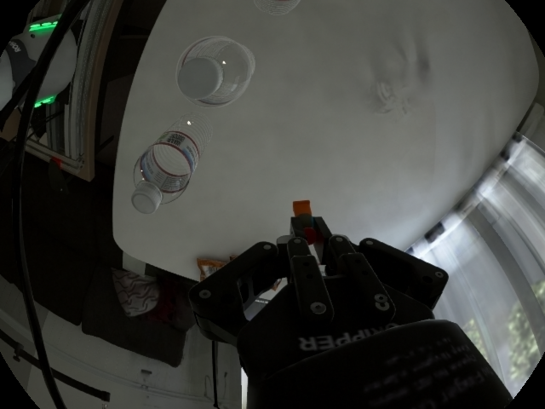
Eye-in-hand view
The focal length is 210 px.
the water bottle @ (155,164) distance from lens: 178 millimetres
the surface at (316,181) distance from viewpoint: 399 millimetres
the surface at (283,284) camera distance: 643 millimetres
